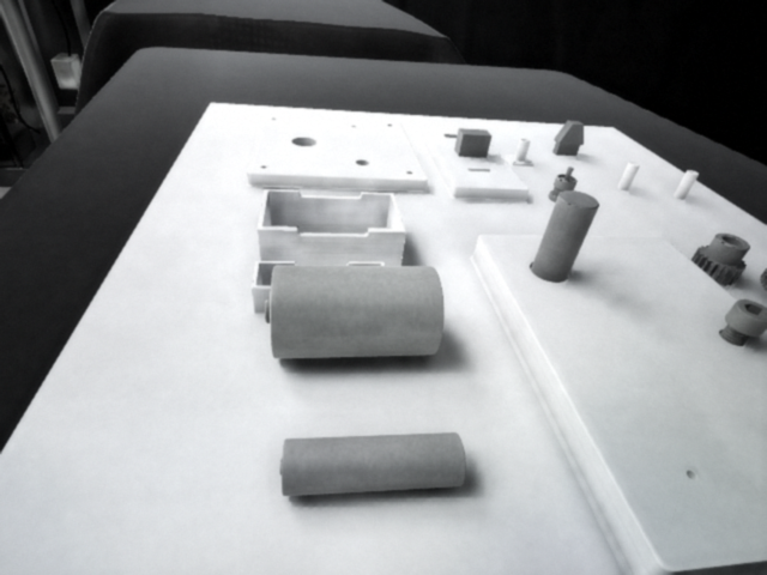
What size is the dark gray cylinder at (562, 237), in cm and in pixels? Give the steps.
Real size ~ 3.9 cm
Opposite edges: (543, 280), (582, 193)
Size in pixels = sqrt((582 - 543)**2 + (280 - 193)**2) = 95 px
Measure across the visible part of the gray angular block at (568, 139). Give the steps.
Real size ~ 2.7 cm
Opposite edges: (568, 121), (568, 155)
Size in pixels = 155 - 121 = 34 px
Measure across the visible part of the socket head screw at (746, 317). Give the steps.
Real size ~ 1.8 cm
Opposite edges: (739, 345), (751, 300)
Size in pixels = sqrt((751 - 739)**2 + (345 - 300)**2) = 47 px
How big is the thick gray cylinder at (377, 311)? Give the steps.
Real size ~ 5.9 cm
Opposite edges: (265, 311), (444, 311)
Size in pixels = 444 - 265 = 179 px
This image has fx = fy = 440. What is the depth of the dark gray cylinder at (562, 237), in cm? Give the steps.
Depth = focal length * real size / size in pixels = 440 * 3.9 / 95 = 18.1 cm
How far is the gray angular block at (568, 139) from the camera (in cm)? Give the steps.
Depth = focal length * real size / size in pixels = 440 * 2.7 / 34 = 34.9 cm
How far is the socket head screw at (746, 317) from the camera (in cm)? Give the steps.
Depth = focal length * real size / size in pixels = 440 * 1.8 / 47 = 16.9 cm
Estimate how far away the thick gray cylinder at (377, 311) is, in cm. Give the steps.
Depth = focal length * real size / size in pixels = 440 * 5.9 / 179 = 14.5 cm
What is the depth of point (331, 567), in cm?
10.9
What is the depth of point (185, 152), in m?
0.293
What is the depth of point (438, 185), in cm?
29.1
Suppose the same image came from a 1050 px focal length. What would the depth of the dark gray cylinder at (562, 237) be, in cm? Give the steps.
Depth = focal length * real size / size in pixels = 1050 * 3.9 / 95 = 43.1 cm
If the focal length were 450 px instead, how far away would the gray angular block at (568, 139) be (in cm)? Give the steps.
Depth = focal length * real size / size in pixels = 450 * 2.7 / 34 = 35.7 cm
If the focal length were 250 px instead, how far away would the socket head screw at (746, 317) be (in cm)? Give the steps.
Depth = focal length * real size / size in pixels = 250 * 1.8 / 47 = 9.6 cm
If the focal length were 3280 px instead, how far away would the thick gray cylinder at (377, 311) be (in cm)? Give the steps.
Depth = focal length * real size / size in pixels = 3280 * 5.9 / 179 = 108.1 cm
